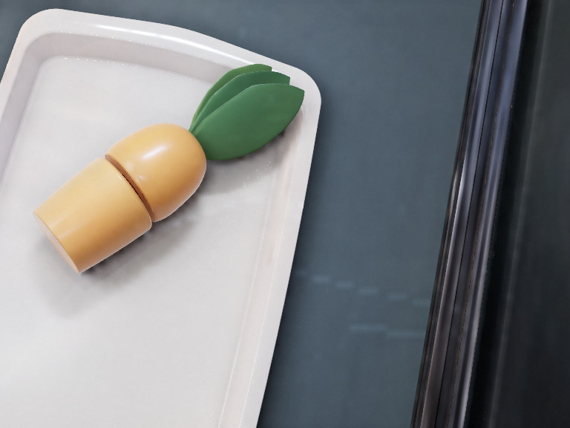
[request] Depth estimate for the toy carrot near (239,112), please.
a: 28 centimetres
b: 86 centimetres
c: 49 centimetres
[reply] c
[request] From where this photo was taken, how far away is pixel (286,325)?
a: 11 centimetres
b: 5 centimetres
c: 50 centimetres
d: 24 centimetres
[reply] c
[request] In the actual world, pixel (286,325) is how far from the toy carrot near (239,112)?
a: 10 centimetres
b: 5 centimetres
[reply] a
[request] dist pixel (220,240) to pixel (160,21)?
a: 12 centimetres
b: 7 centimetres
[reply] a
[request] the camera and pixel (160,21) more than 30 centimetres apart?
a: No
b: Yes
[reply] b
